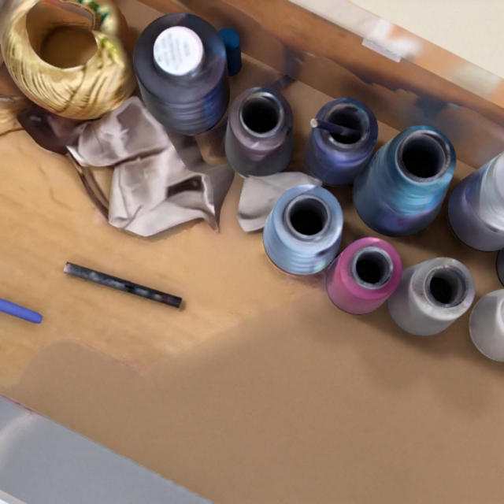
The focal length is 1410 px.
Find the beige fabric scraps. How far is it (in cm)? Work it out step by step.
Pixel: (150, 198)
Endpoints: (109, 224), (182, 134)
Size in the image = sqrt((182 - 109)^2 + (224 - 134)^2) = 116 px
Real size ≈ 8.7 cm
Distance from the camera = focal length * real size / size in the image = 1410 * 8.7 / 116 = 105.7 cm
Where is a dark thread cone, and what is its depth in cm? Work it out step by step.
Pixel: (268, 144)
Endpoints: (226, 132), (293, 132)
Size in the image = 293 - 226 = 67 px
Real size ≈ 4.9 cm
Distance from the camera = focal length * real size / size in the image = 1410 * 4.9 / 67 = 103.1 cm
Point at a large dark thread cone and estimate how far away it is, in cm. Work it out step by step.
Pixel: (190, 49)
Endpoints: (139, 85), (226, 63)
Size in the image = sqrt((226 - 139)^2 + (85 - 63)^2) = 90 px
Real size ≈ 6.1 cm
Distance from the camera = focal length * real size / size in the image = 1410 * 6.1 / 90 = 95.6 cm
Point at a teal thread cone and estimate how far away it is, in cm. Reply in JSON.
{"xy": [391, 181], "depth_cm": 92.4}
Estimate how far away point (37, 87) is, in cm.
99.1
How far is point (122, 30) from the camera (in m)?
1.010
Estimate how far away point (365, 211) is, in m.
1.034
